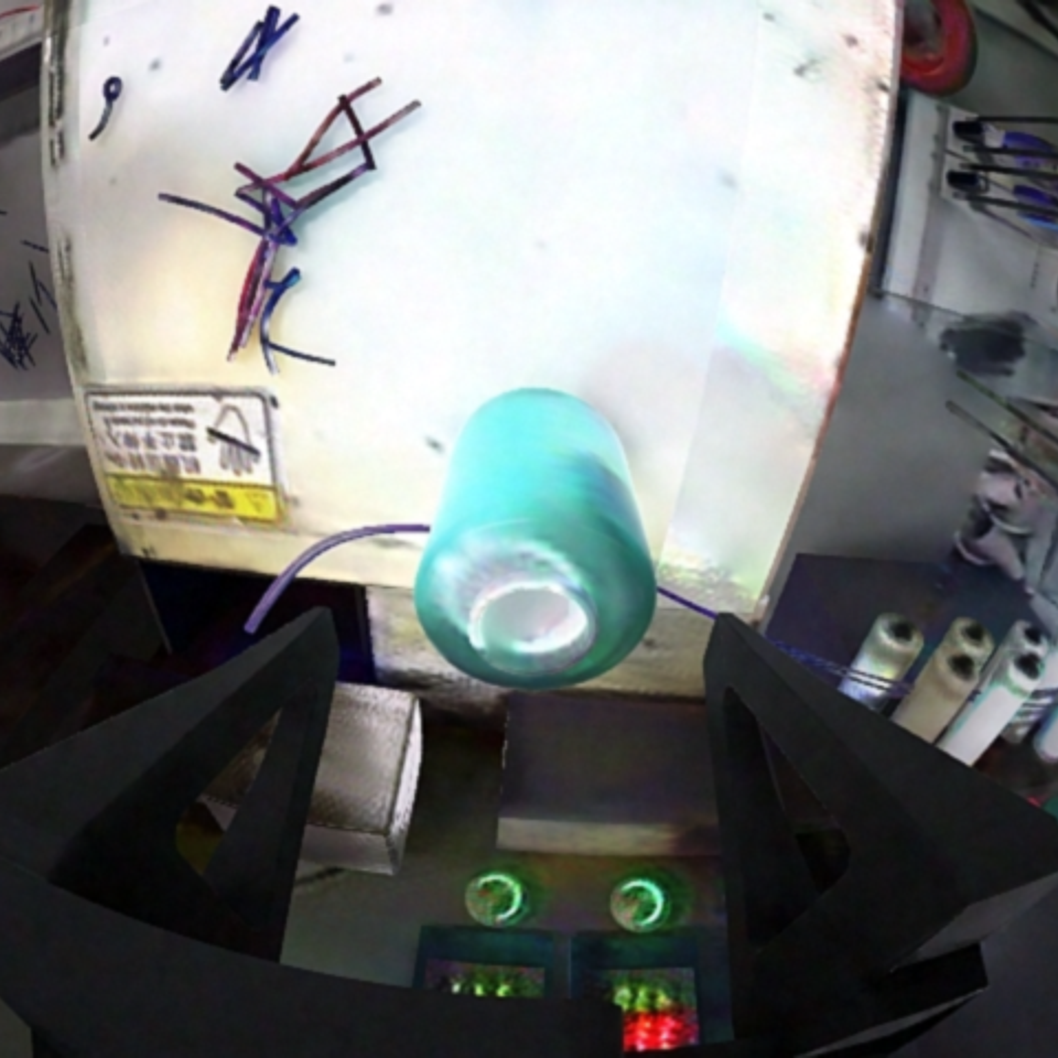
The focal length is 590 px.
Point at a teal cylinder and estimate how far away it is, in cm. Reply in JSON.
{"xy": [510, 580], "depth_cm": 11.3}
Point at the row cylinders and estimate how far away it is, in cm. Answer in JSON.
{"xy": [944, 684], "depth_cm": 16.3}
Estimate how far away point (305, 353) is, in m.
0.161
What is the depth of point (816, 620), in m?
1.097
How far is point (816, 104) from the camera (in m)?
0.112
